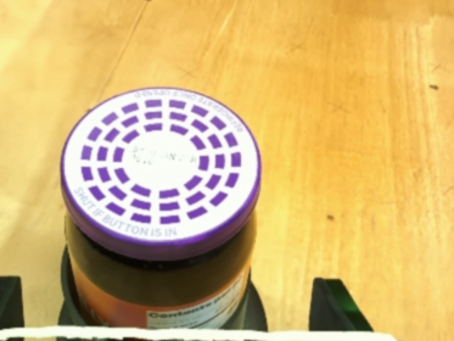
**Question:** how far sideways is the surface at (38,83) from the tool tip
(Unit: centimeters)
**Answer:** 9.2 cm to the left

**Question:** Along the approach direction, how far must the gripper still advance to reach the surface at (409,115)? (Unit: centimeters)
**Answer:** 21.1 cm

**Question:** Is the surface at (409,115) leftwards compared to the claw? Reply YES or NO.
**Answer:** NO

**Question:** How much further along its pointing direction must the tool tip go to reach the level of the surface at (38,83)? (Unit: centimeters)
**Answer:** 24.0 cm

